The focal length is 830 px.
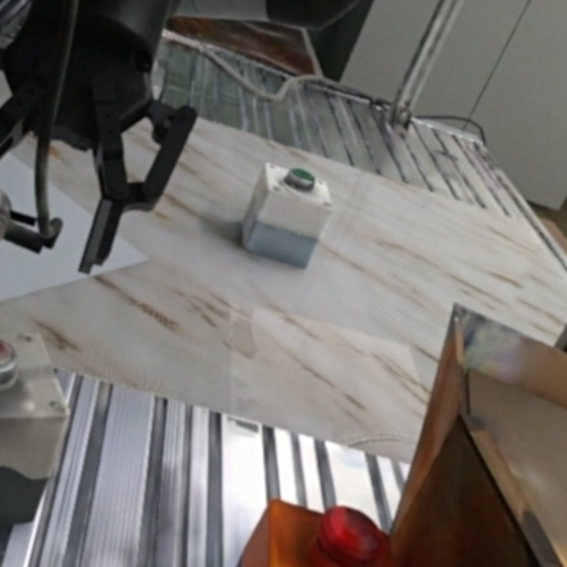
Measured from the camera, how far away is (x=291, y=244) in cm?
81.8

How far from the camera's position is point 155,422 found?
576mm

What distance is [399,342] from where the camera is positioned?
0.781 meters

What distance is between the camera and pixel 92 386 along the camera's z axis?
56.4 centimetres

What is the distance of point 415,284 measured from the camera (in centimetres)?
90.4

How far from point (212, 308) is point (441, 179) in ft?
2.141

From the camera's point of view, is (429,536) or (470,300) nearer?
(429,536)

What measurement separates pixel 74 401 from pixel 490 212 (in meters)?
0.813

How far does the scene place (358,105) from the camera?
1.456 meters

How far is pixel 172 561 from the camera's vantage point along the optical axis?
1.524ft

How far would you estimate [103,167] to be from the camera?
0.436 m

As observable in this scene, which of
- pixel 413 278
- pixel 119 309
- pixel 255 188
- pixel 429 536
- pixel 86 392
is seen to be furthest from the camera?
pixel 413 278

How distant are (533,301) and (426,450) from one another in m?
0.556

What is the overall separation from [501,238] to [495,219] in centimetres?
6.9

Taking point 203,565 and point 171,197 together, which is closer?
point 203,565

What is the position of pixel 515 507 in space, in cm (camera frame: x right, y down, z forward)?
(9.8, 9.5, 36.6)

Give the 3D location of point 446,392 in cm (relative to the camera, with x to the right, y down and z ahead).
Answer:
(8.9, 6.0, 46.6)
